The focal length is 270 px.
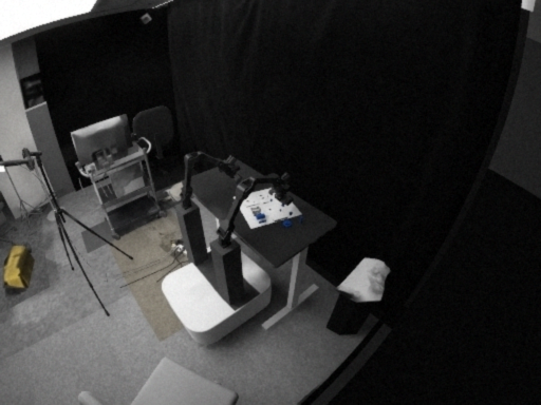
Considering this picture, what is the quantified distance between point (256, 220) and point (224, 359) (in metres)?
1.12

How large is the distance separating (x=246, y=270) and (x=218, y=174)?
2.814ft

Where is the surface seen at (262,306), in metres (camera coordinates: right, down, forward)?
(-0.066, 0.869, 2.137)

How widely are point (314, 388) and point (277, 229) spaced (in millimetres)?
1240

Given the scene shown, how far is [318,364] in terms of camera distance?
1.81 meters

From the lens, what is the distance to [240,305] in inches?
75.72

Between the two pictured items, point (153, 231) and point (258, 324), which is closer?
point (258, 324)

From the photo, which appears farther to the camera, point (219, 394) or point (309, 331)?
point (309, 331)

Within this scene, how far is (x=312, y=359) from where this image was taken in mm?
1846

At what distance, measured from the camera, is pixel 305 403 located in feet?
5.04

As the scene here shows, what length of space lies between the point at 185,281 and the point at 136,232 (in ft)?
4.10

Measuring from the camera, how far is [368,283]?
1.72 metres

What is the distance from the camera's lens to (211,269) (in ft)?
7.19

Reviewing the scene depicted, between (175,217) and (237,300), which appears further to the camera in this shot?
(175,217)

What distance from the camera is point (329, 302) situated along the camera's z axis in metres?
2.28

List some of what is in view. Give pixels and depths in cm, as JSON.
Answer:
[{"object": "cart", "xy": [118, 166], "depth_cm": 244.7}, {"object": "monitor", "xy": [117, 128], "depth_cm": 245.1}, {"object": "light stand", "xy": [37, 156], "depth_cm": 142.0}, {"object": "crumpled white sheet", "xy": [366, 283], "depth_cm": 172.2}]

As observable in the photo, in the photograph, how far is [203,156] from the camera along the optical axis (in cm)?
178.1

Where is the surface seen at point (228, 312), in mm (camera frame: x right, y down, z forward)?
(-309, 818, 1866)
